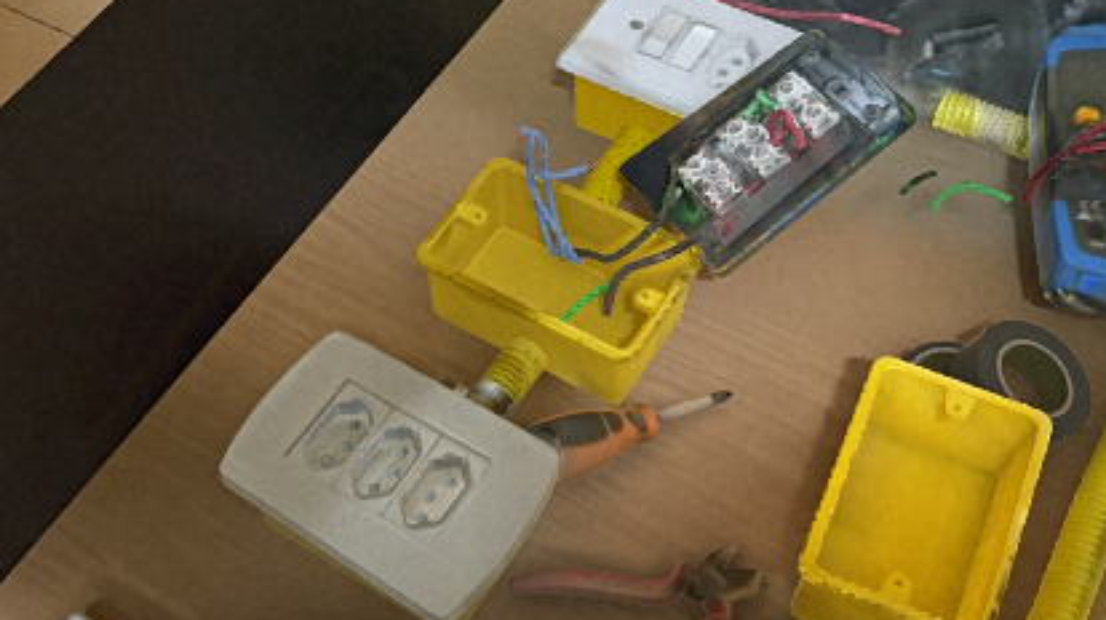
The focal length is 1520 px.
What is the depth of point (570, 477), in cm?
62.5
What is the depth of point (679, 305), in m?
0.667
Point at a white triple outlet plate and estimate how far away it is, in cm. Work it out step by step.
Position in the image: (415, 455)
Edges: (272, 387), (517, 551)
Size in pixels = sqrt((517 - 272)^2 + (551 - 387)^2) = 295 px
Actual size: about 12.2 cm
Distance = focal length * actual size / size in pixels = 1520 * 12.2 / 295 = 62.9 cm
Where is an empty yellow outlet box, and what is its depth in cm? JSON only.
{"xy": [939, 444], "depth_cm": 62.6}
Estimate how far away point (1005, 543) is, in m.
0.559
